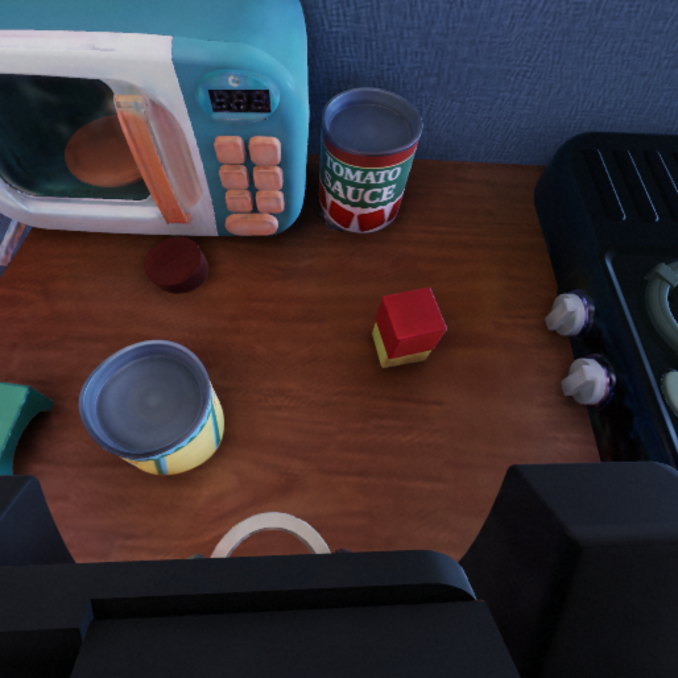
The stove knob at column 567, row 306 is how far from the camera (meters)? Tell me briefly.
Estimated at 0.31 m.

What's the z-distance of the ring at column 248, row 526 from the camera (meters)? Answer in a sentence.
I'd estimate 0.14 m.

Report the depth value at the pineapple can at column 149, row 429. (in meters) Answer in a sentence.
It's 0.24 m away.

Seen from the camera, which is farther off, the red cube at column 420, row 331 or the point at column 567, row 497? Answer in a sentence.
The more distant is the red cube at column 420, row 331.

